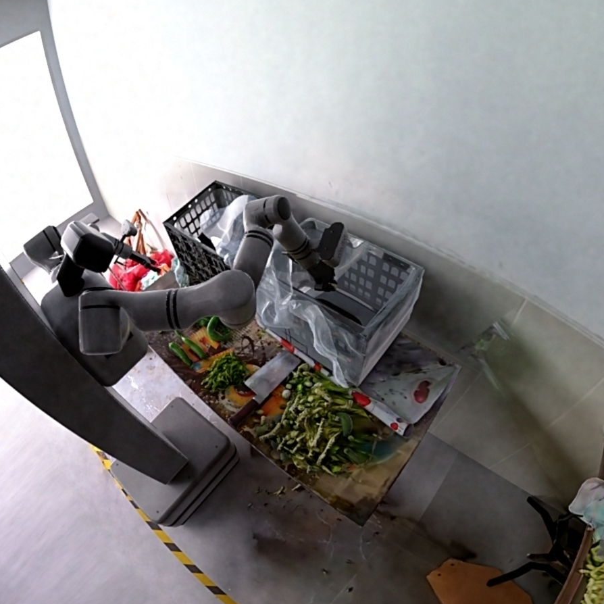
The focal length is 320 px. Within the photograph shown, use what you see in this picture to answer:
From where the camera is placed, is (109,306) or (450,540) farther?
(450,540)

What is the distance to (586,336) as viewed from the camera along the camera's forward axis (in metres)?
0.651

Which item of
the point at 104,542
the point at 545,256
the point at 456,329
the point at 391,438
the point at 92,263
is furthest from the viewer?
the point at 104,542

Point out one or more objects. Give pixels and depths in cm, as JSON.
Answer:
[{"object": "black plastic crate", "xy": [205, 256], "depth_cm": 106.2}, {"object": "cleaver", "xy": [265, 379], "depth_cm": 96.8}]

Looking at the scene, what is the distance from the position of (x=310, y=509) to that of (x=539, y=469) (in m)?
1.119

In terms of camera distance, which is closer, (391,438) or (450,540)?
(391,438)

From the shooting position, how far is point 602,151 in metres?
0.408

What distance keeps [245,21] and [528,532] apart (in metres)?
2.519

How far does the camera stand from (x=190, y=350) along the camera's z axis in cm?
105.8

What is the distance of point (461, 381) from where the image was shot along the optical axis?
113.9cm

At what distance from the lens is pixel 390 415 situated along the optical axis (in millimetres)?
832

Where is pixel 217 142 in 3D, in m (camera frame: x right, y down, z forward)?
(-0.371, -0.695, 1.250)

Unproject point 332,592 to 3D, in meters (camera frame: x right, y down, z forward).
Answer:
(0.122, 1.284, 1.003)

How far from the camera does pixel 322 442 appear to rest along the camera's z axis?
0.801m

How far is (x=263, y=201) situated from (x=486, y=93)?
1.832 ft

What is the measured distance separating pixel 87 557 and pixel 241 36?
242.5 cm

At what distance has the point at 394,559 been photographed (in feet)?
3.567

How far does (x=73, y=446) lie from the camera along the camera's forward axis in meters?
1.474
